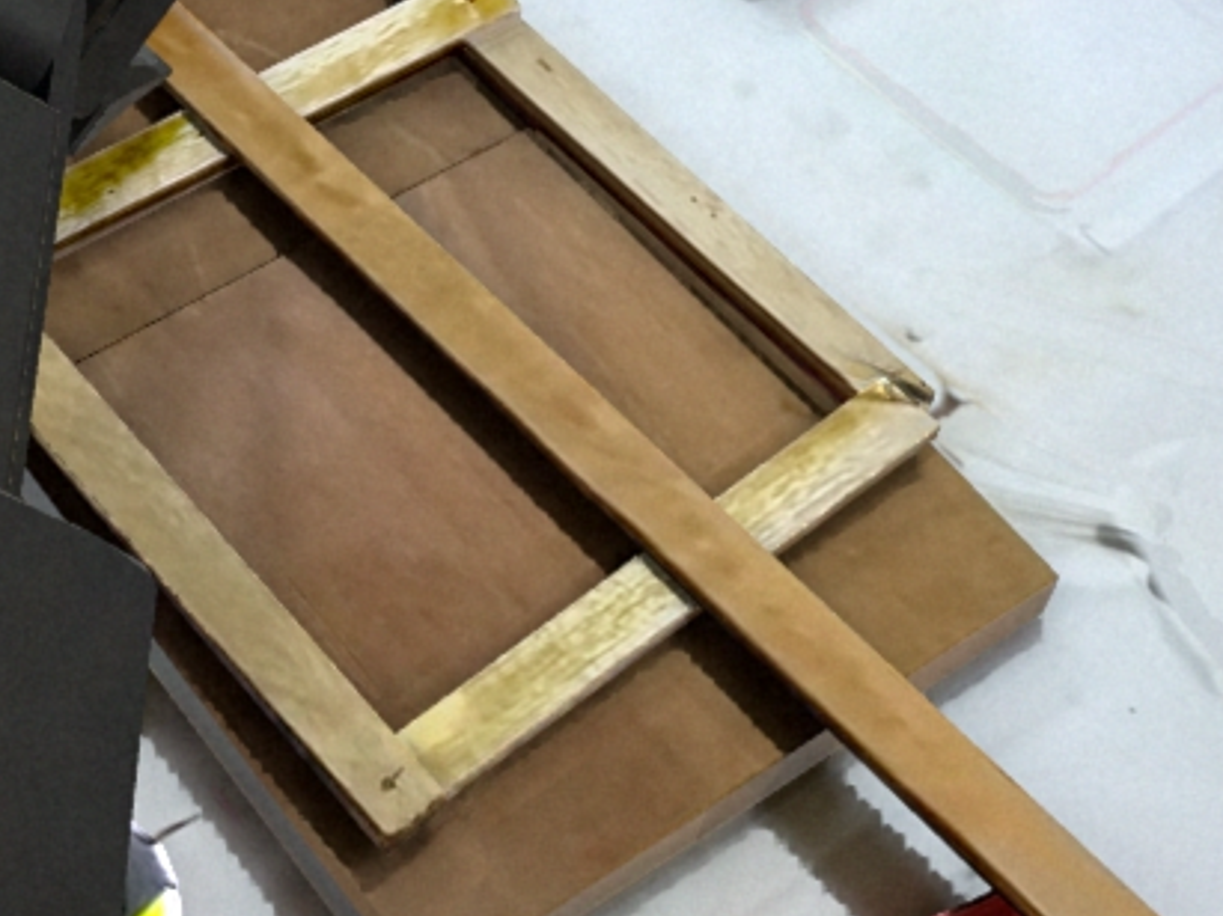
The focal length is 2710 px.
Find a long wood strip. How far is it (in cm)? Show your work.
Location: (712, 548)
Edges: (652, 562), (712, 500)
Size in pixels = √((712 − 652)² + (562 − 500)²) = 86 px
Real size ≈ 2.4 cm
Depth = focal length × real size ÷ size in pixels = 2710 × 2.4 ÷ 86 = 75.6 cm
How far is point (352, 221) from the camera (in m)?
0.792
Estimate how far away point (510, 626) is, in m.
0.729
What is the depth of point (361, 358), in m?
0.781
